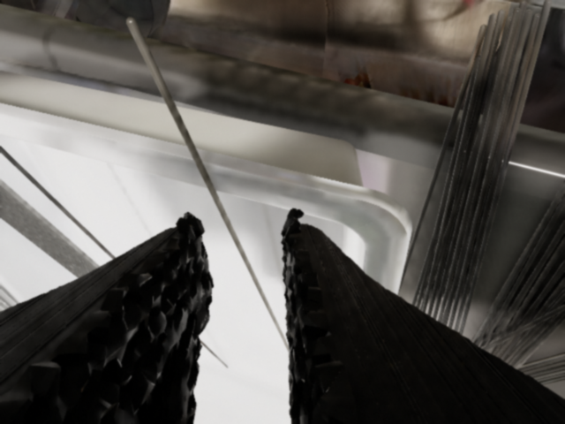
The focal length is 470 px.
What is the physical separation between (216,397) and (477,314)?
1.004ft

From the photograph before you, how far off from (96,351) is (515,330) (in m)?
0.245

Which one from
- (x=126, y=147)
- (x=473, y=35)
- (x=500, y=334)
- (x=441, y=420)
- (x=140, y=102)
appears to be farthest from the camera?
(x=473, y=35)

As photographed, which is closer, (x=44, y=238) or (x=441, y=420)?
(x=441, y=420)

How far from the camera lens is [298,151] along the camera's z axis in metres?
0.177

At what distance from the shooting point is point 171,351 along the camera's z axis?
0.237ft

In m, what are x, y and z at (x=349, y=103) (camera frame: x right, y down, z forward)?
(0.027, -0.045, 0.193)

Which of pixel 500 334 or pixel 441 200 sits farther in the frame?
pixel 500 334

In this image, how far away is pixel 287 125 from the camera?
7.95 inches

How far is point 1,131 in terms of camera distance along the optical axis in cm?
17.4

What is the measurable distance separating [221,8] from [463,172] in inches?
9.68

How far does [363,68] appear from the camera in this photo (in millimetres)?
393

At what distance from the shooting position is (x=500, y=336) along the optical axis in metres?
0.248

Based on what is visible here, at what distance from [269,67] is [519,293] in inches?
6.11

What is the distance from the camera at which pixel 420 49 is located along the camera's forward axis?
0.417 meters

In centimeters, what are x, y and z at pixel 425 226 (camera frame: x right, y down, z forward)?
(6.5, 0.7, 21.4)

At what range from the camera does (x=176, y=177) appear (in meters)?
0.152
